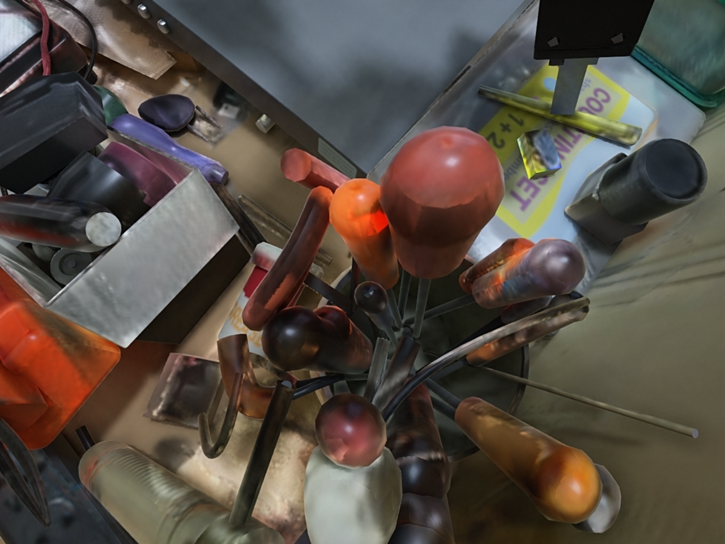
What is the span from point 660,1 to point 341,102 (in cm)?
27.3

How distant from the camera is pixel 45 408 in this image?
7.84 inches

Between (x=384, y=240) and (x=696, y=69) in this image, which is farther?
(x=696, y=69)

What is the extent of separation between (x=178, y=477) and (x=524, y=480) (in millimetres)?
181

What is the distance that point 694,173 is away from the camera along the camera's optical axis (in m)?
0.23

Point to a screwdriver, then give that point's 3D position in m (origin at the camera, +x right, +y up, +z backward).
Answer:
(428, 186), at (0.018, 0.023, -0.103)

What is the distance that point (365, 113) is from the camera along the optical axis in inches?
12.00

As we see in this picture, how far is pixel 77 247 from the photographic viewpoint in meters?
0.18

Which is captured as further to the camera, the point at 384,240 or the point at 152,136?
the point at 152,136

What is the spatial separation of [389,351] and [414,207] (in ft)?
0.77

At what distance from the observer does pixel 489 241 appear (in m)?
0.28

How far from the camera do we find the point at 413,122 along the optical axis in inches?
12.31

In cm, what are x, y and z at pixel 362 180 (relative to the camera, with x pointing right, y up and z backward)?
(0.0, 3.4, -14.0)

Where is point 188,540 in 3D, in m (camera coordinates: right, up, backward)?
(-0.072, -0.111, -0.154)

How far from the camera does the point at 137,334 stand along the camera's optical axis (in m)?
0.23

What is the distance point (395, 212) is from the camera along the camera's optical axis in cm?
11.2

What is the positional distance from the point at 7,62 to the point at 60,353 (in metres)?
0.26

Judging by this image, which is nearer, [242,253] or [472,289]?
[472,289]
